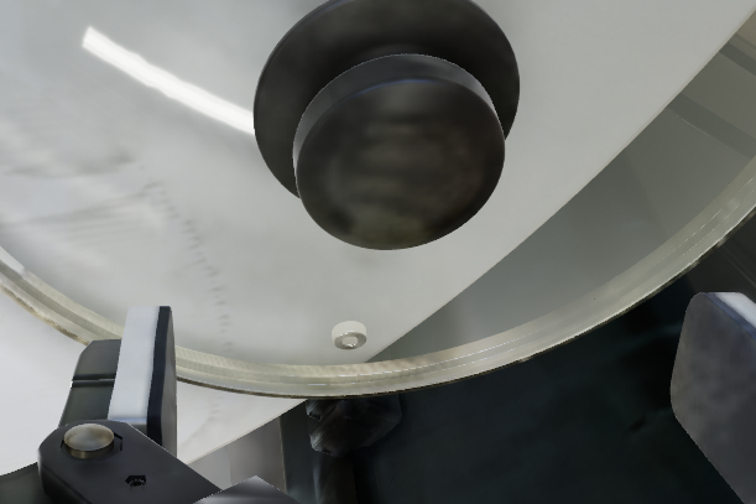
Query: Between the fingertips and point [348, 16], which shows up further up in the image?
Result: point [348, 16]
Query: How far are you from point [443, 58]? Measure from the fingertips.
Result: 7.6 centimeters
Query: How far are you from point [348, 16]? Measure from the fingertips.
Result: 7.8 centimeters
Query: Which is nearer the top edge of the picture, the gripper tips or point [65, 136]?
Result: point [65, 136]
